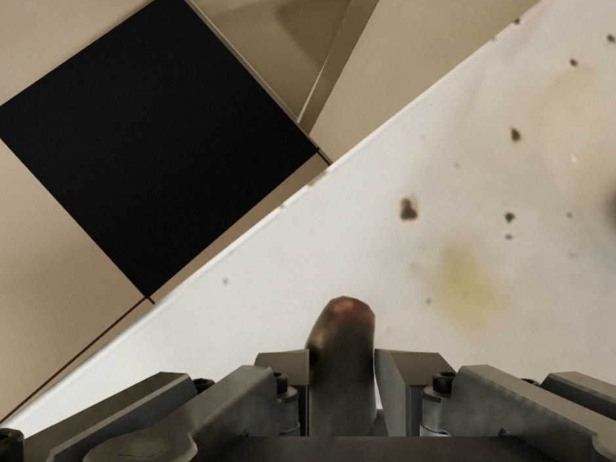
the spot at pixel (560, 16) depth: 27 cm
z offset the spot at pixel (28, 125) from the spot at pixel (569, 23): 78 cm
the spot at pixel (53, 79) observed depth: 108 cm
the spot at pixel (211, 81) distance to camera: 114 cm
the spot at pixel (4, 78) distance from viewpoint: 106 cm
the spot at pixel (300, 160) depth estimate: 115 cm
